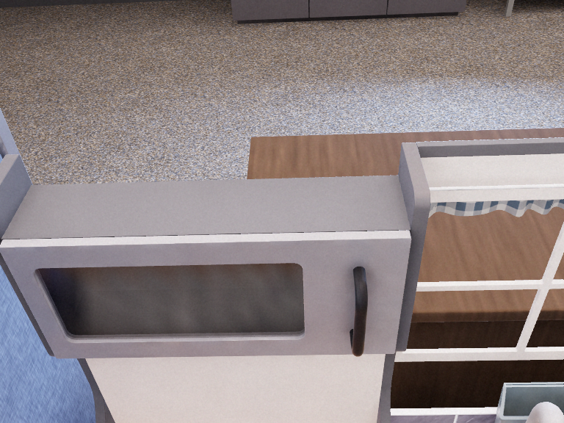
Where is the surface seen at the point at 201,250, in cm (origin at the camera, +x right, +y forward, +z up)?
(-6.3, 44.2, -3.1)

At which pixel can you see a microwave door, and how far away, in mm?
(177, 316), 501 mm

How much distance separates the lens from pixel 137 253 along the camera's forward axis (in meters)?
0.445

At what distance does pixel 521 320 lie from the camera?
81.5 cm

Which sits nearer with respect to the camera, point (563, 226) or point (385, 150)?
point (563, 226)

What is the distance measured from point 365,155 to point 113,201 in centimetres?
69.7

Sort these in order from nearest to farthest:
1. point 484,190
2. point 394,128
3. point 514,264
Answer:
point 484,190
point 514,264
point 394,128

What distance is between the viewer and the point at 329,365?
615 mm

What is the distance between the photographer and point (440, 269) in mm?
867

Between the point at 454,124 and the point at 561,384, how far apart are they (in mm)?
1830

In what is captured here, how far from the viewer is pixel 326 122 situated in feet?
8.017

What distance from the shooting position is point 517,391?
69.8cm

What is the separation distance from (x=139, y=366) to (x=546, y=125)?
2.193m

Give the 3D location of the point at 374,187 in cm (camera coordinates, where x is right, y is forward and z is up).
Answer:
(7.8, 47.7, 2.0)

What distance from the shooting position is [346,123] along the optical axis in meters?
2.428

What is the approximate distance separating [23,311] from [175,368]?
0.199 m

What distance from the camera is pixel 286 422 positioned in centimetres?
69.7

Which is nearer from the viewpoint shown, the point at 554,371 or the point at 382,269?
the point at 382,269
